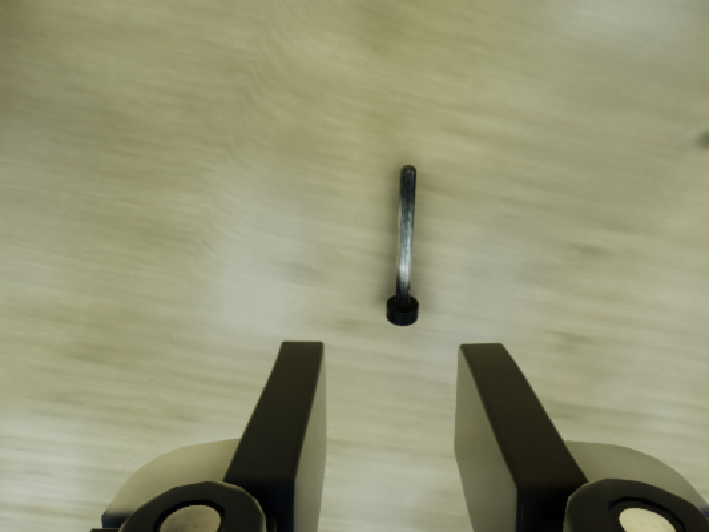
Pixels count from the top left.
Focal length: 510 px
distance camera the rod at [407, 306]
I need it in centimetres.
14.7 centimetres
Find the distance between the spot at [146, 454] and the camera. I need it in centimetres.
19.8 centimetres
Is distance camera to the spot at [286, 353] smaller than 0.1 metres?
Yes
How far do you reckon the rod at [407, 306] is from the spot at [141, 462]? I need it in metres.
0.131 metres
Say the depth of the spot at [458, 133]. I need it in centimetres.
12.6 centimetres
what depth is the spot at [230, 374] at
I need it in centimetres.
17.4 centimetres
